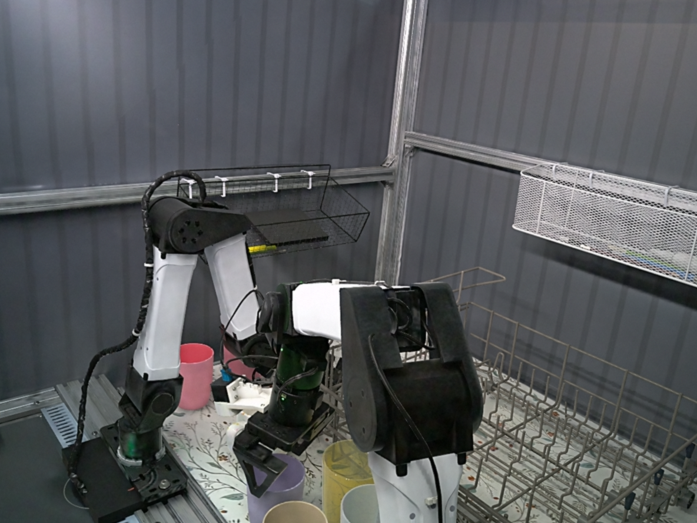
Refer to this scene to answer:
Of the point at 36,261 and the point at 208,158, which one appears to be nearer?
the point at 36,261

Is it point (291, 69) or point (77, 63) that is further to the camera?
point (291, 69)

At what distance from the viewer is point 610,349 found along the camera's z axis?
3.810 ft

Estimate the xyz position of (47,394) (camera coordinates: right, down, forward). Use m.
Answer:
(-0.561, 0.248, 1.110)

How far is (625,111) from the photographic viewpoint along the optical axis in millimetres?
1064

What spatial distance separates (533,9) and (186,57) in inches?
26.56

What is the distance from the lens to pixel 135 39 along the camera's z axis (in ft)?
3.40

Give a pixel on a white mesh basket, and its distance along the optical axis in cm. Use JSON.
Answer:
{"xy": [665, 198], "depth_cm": 99.6}

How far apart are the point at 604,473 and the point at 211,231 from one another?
76.0 cm

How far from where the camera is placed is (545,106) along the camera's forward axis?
46.64 inches

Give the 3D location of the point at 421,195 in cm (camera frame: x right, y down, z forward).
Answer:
(18.1, -16.4, 148.5)

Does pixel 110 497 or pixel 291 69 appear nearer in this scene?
pixel 110 497

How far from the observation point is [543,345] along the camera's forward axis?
128.0 centimetres

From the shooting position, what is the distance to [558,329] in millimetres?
1246

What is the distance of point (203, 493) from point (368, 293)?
0.59m

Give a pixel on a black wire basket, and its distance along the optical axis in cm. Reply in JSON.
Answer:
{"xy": [276, 176], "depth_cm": 126.2}

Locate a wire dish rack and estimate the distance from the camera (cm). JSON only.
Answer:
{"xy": [656, 503], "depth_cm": 82.8}

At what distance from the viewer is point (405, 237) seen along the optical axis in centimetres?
155.5

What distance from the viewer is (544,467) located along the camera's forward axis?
875 mm

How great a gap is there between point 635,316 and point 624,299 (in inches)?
1.40
